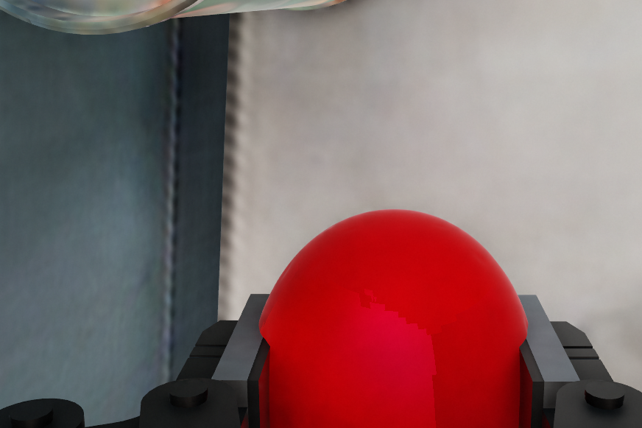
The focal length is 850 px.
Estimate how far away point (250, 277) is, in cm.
20.5
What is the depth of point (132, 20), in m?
0.11
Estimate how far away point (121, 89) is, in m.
0.21
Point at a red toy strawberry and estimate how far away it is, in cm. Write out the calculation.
Position in the image: (395, 295)
Edge pixels: (269, 368), (519, 390)
Size in the image = √((519 - 269)² + (390 - 368)²) = 251 px
Physical size ≈ 3.7 cm
Distance = focal length · physical size / size in the image = 850 · 3.7 / 251 = 12.5 cm
